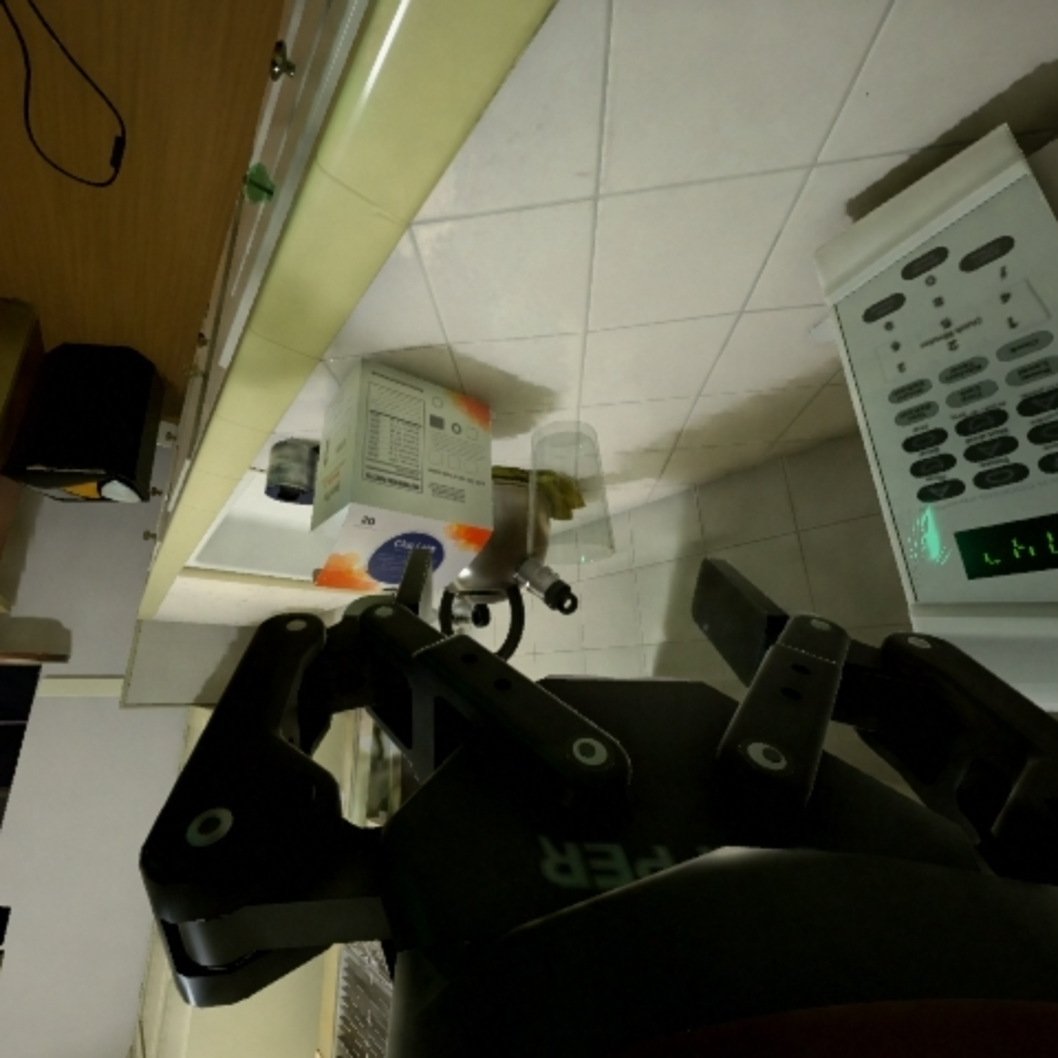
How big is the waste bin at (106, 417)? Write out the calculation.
Physical size ≈ 57.1 cm
Edges: (72, 502), (95, 344)
Apparent size = sqrt((95 - 72)^2 + (502 - 344)^2) = 160 px
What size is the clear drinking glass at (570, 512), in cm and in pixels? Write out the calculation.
Physical size ≈ 14.9 cm
Edges: (570, 421), (570, 563)
Apparent size = 563 - 421 = 142 px
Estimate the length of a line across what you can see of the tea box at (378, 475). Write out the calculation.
Physical size ≈ 15.7 cm
Edges: (317, 470), (491, 486)
Apparent size = sqrt((491 - 317)^2 + (486 - 470)^2) = 175 px
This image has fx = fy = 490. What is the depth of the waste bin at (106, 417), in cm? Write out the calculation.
Distance from the camera = focal length * physical size / apparent size = 490 * 57.1 / 160 = 174.9 cm
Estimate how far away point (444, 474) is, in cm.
42.0
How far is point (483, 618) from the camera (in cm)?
64.8
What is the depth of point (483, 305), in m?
0.349
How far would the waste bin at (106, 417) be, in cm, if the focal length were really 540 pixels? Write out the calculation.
Distance from the camera = focal length * physical size / apparent size = 540 * 57.1 / 160 = 192.7 cm
